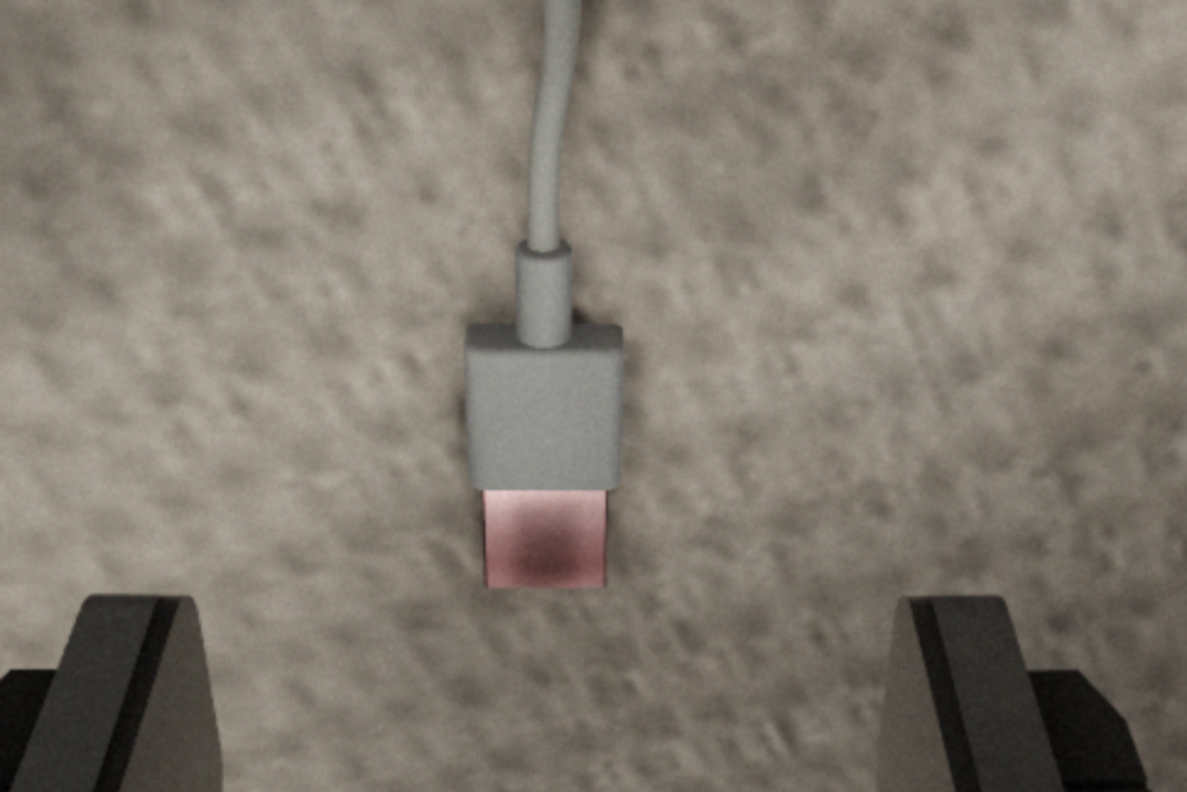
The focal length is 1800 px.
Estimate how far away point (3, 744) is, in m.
0.118
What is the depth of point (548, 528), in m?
0.172
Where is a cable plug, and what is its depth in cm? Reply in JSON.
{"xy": [557, 398], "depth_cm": 16.3}
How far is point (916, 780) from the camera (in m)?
0.121
